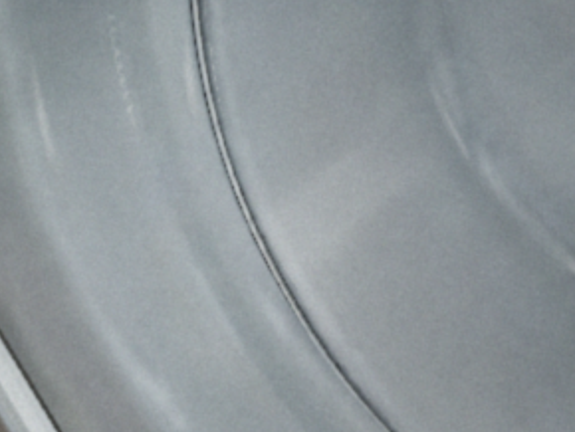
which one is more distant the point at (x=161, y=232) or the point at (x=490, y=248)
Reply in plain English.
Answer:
Probably the point at (x=490, y=248).
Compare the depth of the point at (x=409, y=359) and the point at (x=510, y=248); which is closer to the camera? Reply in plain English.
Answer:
Looks like the point at (x=409, y=359).
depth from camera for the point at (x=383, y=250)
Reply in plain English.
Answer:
About 246 mm.
